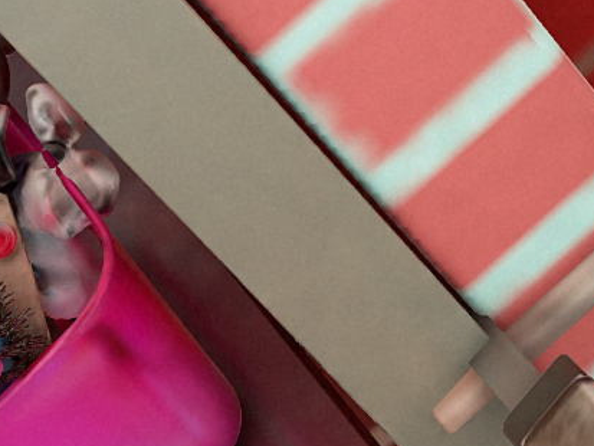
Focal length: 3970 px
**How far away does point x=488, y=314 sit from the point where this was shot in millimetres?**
The z-distance from the camera to point x=488, y=314 is 1196 mm.

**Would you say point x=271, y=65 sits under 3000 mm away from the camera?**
yes

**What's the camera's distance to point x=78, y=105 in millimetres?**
The distance from the camera to point x=78, y=105 is 1071 mm.

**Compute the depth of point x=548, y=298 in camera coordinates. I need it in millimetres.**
Point x=548, y=298 appears at a camera distance of 1190 mm.

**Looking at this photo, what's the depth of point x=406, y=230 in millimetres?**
From the look of it, point x=406, y=230 is 1167 mm from the camera.

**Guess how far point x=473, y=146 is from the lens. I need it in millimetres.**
The distance from the camera to point x=473, y=146 comes out to 1159 mm.

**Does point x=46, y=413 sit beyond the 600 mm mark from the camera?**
yes

